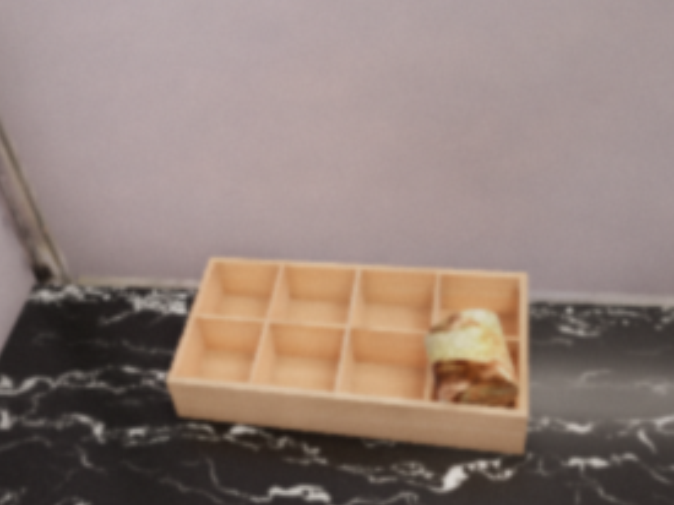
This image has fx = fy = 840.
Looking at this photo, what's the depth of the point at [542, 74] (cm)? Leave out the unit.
74.5
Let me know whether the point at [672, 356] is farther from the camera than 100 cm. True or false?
False.
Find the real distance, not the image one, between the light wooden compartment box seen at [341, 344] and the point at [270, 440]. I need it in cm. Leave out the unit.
11.0
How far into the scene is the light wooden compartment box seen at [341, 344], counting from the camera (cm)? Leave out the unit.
78.7
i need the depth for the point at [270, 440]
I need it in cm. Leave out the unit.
75.4
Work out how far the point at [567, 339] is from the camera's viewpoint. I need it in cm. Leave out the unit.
81.2
